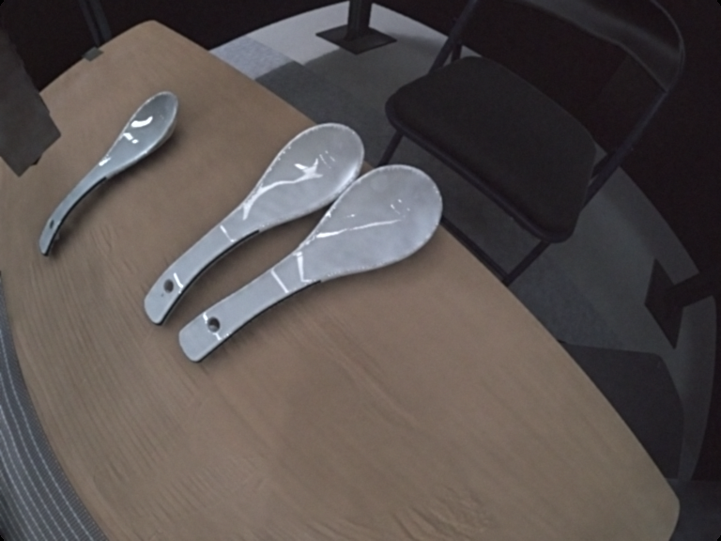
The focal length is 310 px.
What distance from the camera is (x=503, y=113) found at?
1.477ft

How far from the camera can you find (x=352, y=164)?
0.485ft

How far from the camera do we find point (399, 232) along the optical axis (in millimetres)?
147

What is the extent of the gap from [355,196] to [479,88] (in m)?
0.497

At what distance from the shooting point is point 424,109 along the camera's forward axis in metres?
0.430

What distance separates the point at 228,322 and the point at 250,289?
16 millimetres

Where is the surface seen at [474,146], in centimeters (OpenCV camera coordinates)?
(17.0, -18.5, 41.2)

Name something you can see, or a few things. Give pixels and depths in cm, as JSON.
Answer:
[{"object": "folding chair", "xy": [530, 178], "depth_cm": 39.9}, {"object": "white soup spoon", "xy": [158, 129], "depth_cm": 16.3}]

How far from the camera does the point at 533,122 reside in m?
0.455

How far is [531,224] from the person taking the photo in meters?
0.407

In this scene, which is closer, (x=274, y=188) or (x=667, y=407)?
(x=274, y=188)

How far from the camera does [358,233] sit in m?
0.143

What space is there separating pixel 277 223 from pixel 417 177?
0.226 ft

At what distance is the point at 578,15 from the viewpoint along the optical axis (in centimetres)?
33.4

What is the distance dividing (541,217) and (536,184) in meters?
0.052

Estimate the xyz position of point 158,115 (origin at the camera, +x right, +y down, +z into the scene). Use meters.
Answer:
(-0.139, -0.106, 0.161)

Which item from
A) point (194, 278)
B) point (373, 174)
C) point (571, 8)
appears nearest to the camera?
point (194, 278)

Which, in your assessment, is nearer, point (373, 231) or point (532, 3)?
point (373, 231)
